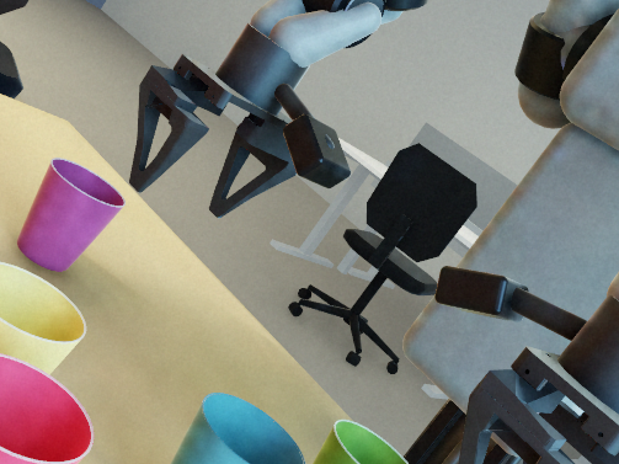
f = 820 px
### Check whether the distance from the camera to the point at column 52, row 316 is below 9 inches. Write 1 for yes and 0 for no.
0

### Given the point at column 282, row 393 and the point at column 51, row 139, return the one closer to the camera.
It looks like the point at column 282, row 393 is nearer.

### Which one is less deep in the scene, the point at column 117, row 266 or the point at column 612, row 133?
The point at column 612, row 133 is in front.

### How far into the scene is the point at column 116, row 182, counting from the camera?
Somewhere near 45 inches.

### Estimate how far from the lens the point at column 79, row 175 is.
Looks like 31 inches.

